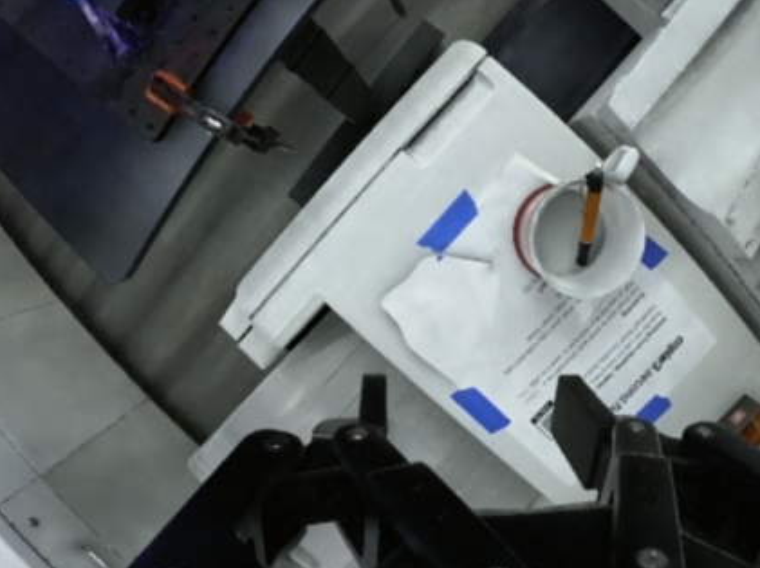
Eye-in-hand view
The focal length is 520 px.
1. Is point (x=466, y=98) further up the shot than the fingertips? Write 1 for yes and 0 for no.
1
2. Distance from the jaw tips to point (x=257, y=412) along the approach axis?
Approximately 36.4 centimetres
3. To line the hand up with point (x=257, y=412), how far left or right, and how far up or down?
Left 16.5 centimetres, down 19.5 centimetres
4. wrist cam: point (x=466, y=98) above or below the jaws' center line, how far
Up 13.9 centimetres
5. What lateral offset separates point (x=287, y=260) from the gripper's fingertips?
Left 11.6 centimetres
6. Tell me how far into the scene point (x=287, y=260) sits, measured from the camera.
Approximately 49.3 centimetres
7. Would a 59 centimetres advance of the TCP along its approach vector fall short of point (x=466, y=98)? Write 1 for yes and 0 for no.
0
